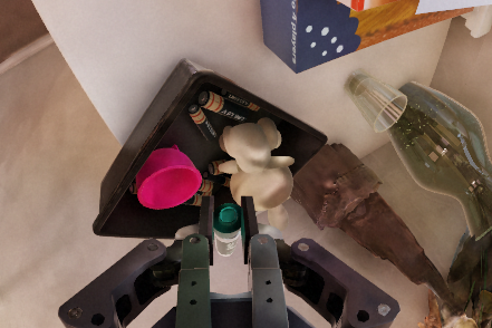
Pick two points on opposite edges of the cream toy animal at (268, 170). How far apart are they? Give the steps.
Real size: about 6.5 cm
Edges: (231, 190), (292, 158)
Apparent size = sqrt((292 - 231)^2 + (190 - 158)^2) = 69 px
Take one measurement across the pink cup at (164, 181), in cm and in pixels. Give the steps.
Real size: about 5.7 cm
Edges: (142, 204), (188, 157)
Apparent size = sqrt((188 - 142)^2 + (204 - 157)^2) = 66 px
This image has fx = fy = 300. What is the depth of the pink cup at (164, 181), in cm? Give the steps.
Distance from the camera = focal length * real size / apparent size = 300 * 5.7 / 66 = 25.9 cm
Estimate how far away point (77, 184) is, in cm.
56.4
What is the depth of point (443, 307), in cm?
27.4
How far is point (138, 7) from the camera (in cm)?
17.3
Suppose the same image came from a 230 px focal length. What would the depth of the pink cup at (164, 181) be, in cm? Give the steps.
Distance from the camera = focal length * real size / apparent size = 230 * 5.7 / 66 = 19.9 cm
